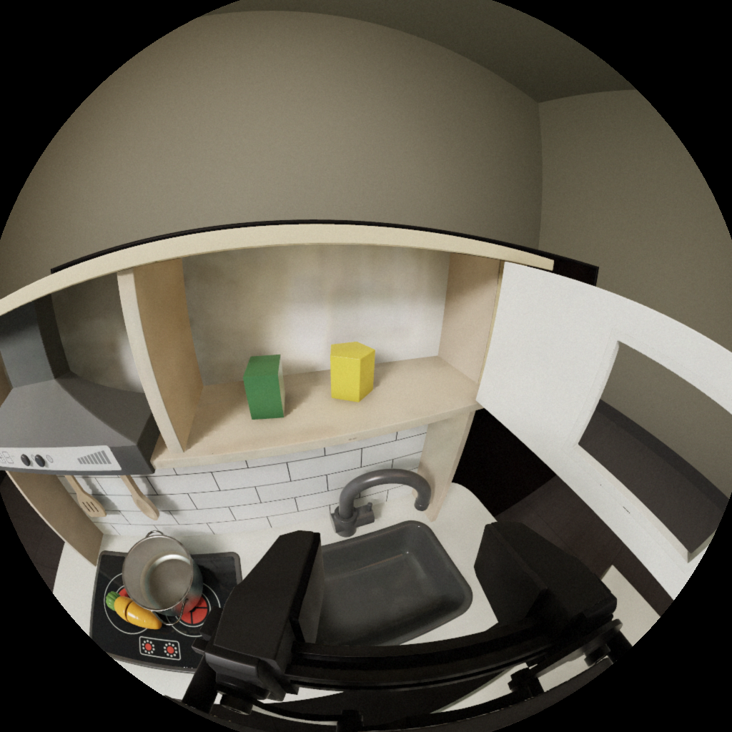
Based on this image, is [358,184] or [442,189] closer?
[358,184]

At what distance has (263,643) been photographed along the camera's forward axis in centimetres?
2.6

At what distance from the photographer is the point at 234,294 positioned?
21.0cm

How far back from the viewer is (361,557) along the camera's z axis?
349 mm

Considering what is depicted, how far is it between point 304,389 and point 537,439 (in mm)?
198

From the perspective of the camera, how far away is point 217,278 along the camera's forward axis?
198mm

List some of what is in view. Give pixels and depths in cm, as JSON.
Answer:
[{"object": "yellow block", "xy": [346, 369], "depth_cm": 21.1}, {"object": "faucet", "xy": [412, 476], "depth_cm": 30.6}, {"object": "wooden spoon", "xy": [148, 510], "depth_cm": 23.3}, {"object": "wooden slotted spatula", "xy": [101, 511], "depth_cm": 20.4}, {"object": "pot", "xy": [151, 563], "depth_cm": 22.8}, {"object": "green block", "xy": [263, 376], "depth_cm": 17.9}]

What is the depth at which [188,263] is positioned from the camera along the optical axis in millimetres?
182

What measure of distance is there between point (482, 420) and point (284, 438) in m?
1.562

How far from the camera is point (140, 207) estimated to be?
86.5 centimetres

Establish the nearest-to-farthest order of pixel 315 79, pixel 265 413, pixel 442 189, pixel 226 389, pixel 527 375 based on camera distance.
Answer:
pixel 527 375 < pixel 265 413 < pixel 226 389 < pixel 315 79 < pixel 442 189

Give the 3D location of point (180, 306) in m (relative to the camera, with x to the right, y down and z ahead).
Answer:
(-0.152, -0.049, 0.178)

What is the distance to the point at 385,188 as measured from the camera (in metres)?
1.315

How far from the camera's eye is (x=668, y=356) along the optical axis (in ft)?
0.227

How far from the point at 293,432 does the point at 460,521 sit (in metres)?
0.351

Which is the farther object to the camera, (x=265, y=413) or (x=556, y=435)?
(x=265, y=413)

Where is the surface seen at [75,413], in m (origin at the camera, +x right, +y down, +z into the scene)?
(-0.214, 0.035, 0.110)

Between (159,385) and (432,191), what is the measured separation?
1786 mm
